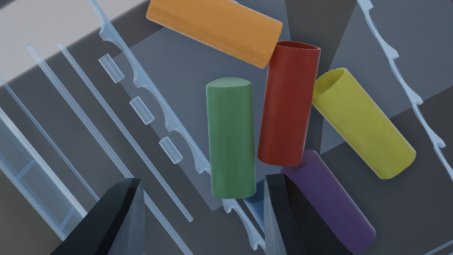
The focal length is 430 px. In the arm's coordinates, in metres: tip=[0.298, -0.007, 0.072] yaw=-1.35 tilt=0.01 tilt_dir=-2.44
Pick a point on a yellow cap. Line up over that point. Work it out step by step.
Yellow cap: at (377, 136)
Where the gripper would land: (210, 165)
Gap right in the picture ≈ 0.046 m
Gap up in the picture ≈ 0.012 m
Picture right, in the arm's axes = (cos(yaw), sin(yaw)) = (cos(-1.35), sin(-1.35)) = (0.219, -0.976)
Picture up, in the arm's axes = (-sin(yaw), cos(yaw)) = (0.976, 0.219)
Move = gap right × picture right + gap up × picture up = 0.046 × (0.219, -0.976) + 0.012 × (0.976, 0.219) = (0.022, -0.042) m
New position = tip + move = (0.298, -0.007) + (0.022, -0.042) = (0.320, -0.049) m
Distance to move = √(0.022² + (-0.042)²) = 0.047 m
Lined up already (within 0.02 m)? 0.047 ≥ 0.02, so no
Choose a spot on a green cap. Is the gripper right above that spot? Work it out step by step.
Green cap: at (241, 163)
Where the gripper would land: (210, 165)
Gap right in the picture ≈ 0.009 m
Gap up in the picture ≈ 0.005 m
Picture right, in the arm's axes = (cos(yaw), sin(yaw)) = (cos(-1.35), sin(-1.35)) = (0.219, -0.976)
Picture up, in the arm's axes = (-sin(yaw), cos(yaw)) = (0.976, 0.219)
Move = gap right × picture right + gap up × picture up = 0.009 × (0.219, -0.976) + 0.005 × (0.976, 0.219) = (0.007, -0.008) m
New position = tip + move = (0.298, -0.007) + (0.007, -0.008) = (0.305, -0.015) m
Distance to move = √(0.007² + (-0.008)²) = 0.011 m
Lined up (within 0.02 m)? 0.011 < 0.02, so yes
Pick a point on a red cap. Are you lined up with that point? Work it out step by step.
Red cap: at (290, 69)
Where the gripper would land: (210, 165)
Gap right in the picture ≈ 0.021 m
Gap up in the picture ≈ 0.031 m
Picture right, in the arm's axes = (cos(yaw), sin(yaw)) = (cos(-1.35), sin(-1.35)) = (0.219, -0.976)
Picture up, in the arm's axes = (-sin(yaw), cos(yaw)) = (0.976, 0.219)
Move = gap right × picture right + gap up × picture up = 0.021 × (0.219, -0.976) + 0.031 × (0.976, 0.219) = (0.035, -0.014) m
New position = tip + move = (0.298, -0.007) + (0.035, -0.014) = (0.333, -0.021) m
Distance to move = √(0.035² + (-0.014)²) = 0.038 m
Lined up (within 0.02 m)? 0.038 ≥ 0.02, so no
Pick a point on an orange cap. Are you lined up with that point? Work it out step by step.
Orange cap: at (182, 8)
Where the gripper would land: (210, 165)
Gap right in the picture ≈ -0.006 m
Gap up in the picture ≈ 0.046 m
Picture right, in the arm's axes = (cos(yaw), sin(yaw)) = (cos(-1.35), sin(-1.35)) = (0.219, -0.976)
Picture up, in the arm's axes = (-sin(yaw), cos(yaw)) = (0.976, 0.219)
Move = gap right × picture right + gap up × picture up = -0.006 × (0.219, -0.976) + 0.046 × (0.976, 0.219) = (0.044, 0.016) m
New position = tip + move = (0.298, -0.007) + (0.044, 0.016) = (0.342, 0.009) m
Distance to move = √(0.044² + 0.016²) = 0.047 m
Lined up (within 0.02 m)? 0.047 ≥ 0.02, so no
